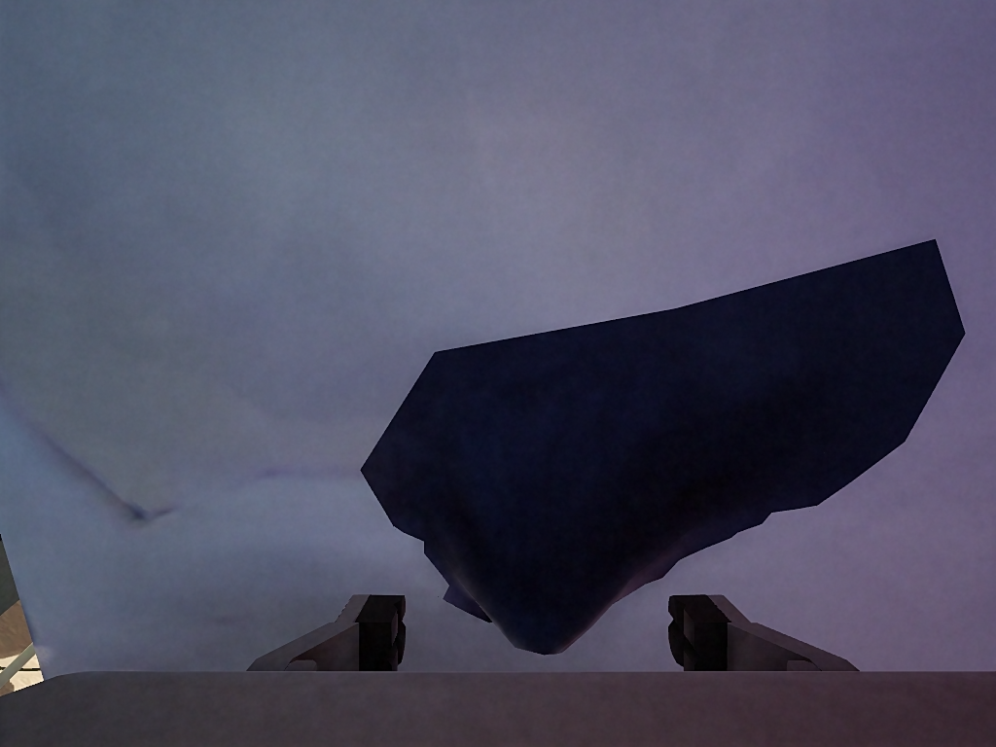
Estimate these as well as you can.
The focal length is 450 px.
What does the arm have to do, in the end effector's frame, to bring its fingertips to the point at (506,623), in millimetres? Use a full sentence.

In the tool frame, the offset from the fingertips to the point at (506,623) is 9 mm left, 14 mm down and 21 mm forward.

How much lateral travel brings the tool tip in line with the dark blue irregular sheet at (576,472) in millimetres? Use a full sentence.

Measured left/right from the fingertips, the dark blue irregular sheet sits 15 mm right.

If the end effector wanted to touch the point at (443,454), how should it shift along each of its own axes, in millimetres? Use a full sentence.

In the end effector's own frame, reaching the point at (443,454) takes a move of 31 mm left, 42 mm up and 32 mm forward.

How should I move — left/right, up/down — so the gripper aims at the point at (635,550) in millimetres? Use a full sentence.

To line the gripper up with the point at (635,550), it should move 37 mm right and 10 mm up.

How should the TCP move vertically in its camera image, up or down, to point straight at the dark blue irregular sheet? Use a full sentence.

In the camera picture, the jaws need to travel toward the dark blue irregular sheet by going up.

